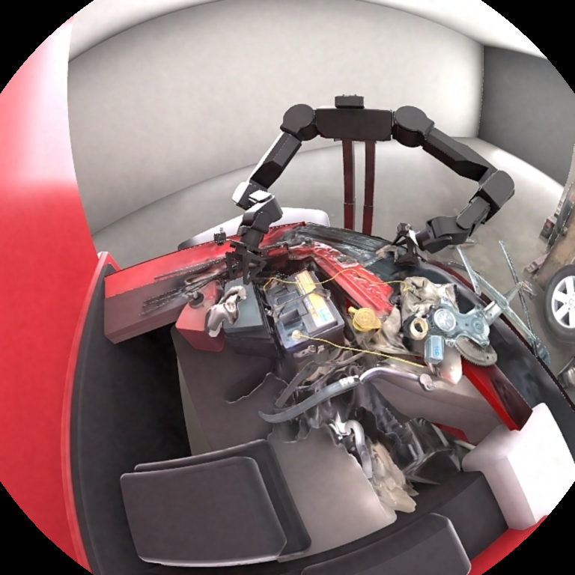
### So how far away from us is the hose located at (327, 393) in this picture (centimetres)? Format: JSON
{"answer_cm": 51.8}

### How much distance separates the camera from the point at (132, 352) (centimetres)? Format: JSON
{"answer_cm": 82.7}

### Is the distance from the camera to the white dirty rag located at (213, 316) greater than the distance to the window regulator located at (436, 329)? Format: JSON
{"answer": true}

### Am I right that the point at (183, 452) is closer to the camera than the point at (61, 236), or not? Format: JSON
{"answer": false}

### Let me know the depth of the black box located at (269, 345). I need it in centimetres. Format: JSON
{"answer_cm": 62.8}

### Camera-to-point at (385, 332) range (centimetres)? Format: JSON
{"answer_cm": 54.8}

### At what distance from the camera does the long curved grey tube located at (284, 394) appear (centimetres)? Format: JSON
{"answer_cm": 55.1}

